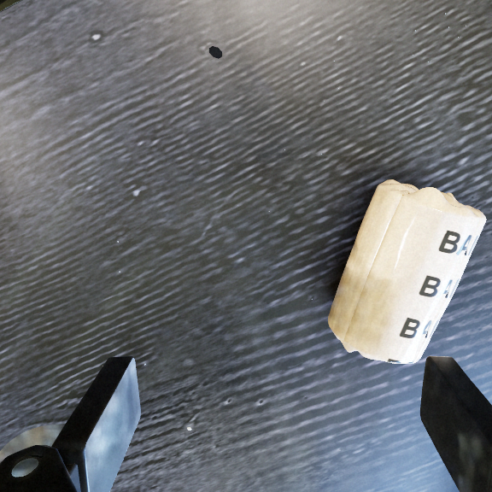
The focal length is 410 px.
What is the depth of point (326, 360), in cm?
24.0
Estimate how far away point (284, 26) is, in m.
0.192
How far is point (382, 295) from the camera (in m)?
0.181
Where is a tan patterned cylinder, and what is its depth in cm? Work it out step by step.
Position in the image: (373, 302)
Endpoints: (364, 356), (437, 189)
Apparent size = sqrt((437 - 364)**2 + (356 - 189)**2) = 182 px
Physical size ~ 8.0 cm
Distance = focal length * physical size / apparent size = 410 * 8.0 / 182 = 18.0 cm
